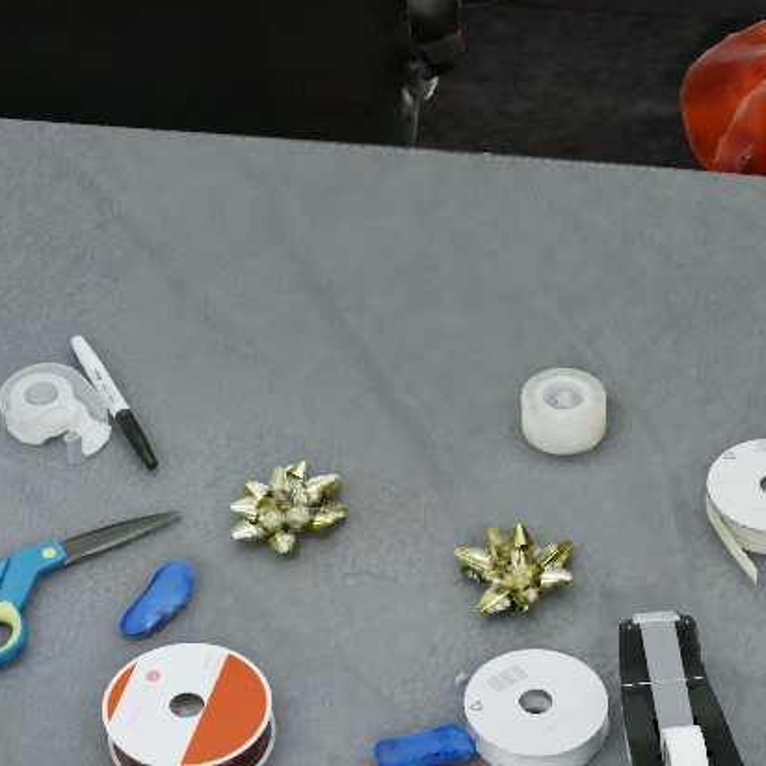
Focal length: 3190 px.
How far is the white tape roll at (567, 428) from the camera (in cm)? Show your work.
True size ≈ 5.2 cm
Opposite edges: (522, 411), (605, 411)
Size in pixels = 605 - 522 = 83 px
Depth = focal length × true size / size in pixels = 3190 × 5.2 / 83 = 199.9 cm
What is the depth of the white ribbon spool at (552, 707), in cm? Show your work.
True size ≈ 8.2 cm
Opposite edges: (464, 707), (607, 707)
Size in pixels = 607 - 464 = 143 px
Depth = focal length × true size / size in pixels = 3190 × 8.2 / 143 = 182.9 cm
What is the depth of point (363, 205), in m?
2.247
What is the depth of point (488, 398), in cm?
207.8
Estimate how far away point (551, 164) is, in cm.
226.0
